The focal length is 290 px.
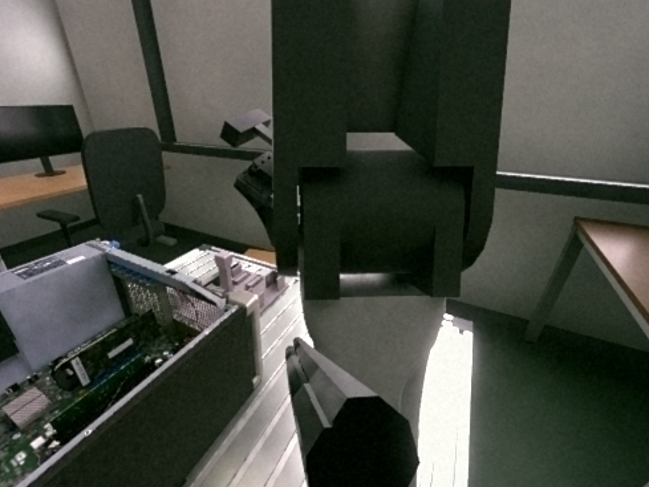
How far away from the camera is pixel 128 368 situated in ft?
1.418

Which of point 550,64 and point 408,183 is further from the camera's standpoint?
point 550,64

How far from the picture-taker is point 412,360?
132 mm

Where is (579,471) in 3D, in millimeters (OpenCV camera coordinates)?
(931, 852, 1173)

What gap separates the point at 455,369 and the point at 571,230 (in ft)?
4.586

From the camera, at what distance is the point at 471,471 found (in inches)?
44.72

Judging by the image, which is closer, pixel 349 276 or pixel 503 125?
pixel 349 276

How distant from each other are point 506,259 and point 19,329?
1968 millimetres

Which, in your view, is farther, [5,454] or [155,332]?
[155,332]

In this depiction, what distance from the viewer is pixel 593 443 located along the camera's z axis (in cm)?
127.3

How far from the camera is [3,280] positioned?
1.368 ft

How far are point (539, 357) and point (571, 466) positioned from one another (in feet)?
1.879

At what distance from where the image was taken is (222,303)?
1.387ft

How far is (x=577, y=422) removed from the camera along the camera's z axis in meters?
1.350

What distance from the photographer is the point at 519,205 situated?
1.589 meters

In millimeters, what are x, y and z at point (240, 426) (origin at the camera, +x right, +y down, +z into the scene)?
(-130, 277, 425)

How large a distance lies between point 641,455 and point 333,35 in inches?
74.43

